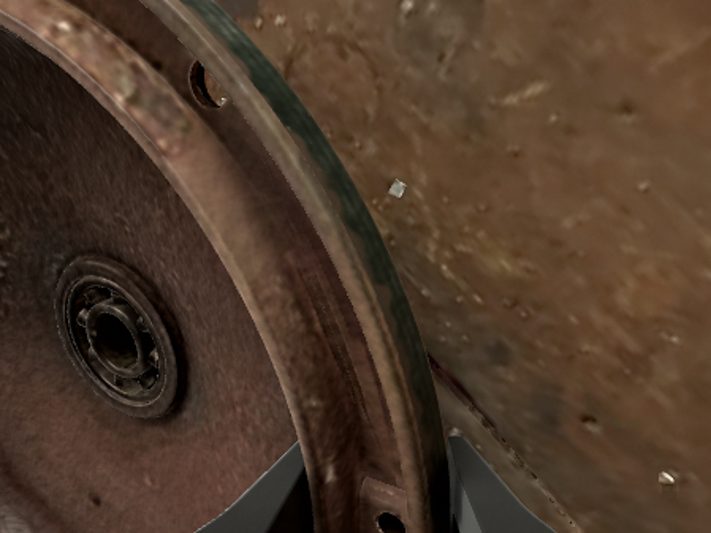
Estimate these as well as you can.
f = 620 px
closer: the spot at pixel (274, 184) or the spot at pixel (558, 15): The spot at pixel (274, 184).
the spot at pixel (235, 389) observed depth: 145 mm.
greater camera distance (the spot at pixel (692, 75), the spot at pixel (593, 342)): The spot at pixel (593, 342).
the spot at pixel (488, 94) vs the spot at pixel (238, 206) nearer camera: The spot at pixel (238, 206).
